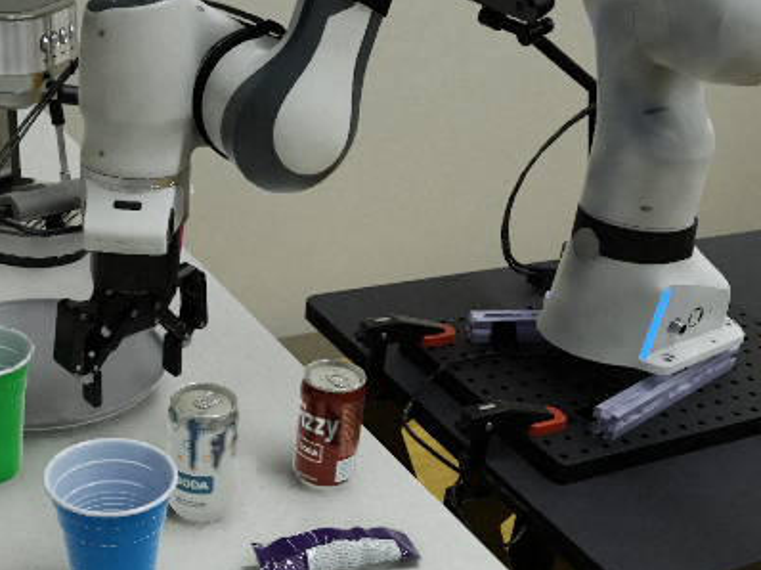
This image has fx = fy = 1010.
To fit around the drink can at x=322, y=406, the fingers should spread fifty-six millimetres.
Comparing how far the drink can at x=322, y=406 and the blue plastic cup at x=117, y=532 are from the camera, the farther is the drink can.
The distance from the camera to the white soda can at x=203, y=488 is eight hundred fifteen millimetres.
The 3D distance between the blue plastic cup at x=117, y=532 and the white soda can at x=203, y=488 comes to one hundred fifty-three millimetres.
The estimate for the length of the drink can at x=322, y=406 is one hundred thirteen millimetres.
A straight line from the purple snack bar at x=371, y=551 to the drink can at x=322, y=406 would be one hundred thirty millimetres long.
